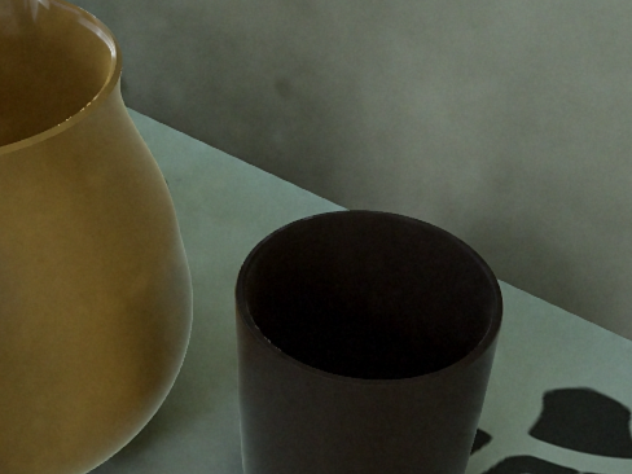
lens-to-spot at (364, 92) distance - 17.2 inches.
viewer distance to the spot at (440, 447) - 12.0 inches.
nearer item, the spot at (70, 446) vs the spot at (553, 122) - The spot at (70, 446).
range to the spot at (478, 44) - 15.5 inches.
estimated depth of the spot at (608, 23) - 14.2 inches.
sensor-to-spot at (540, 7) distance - 14.7 inches.
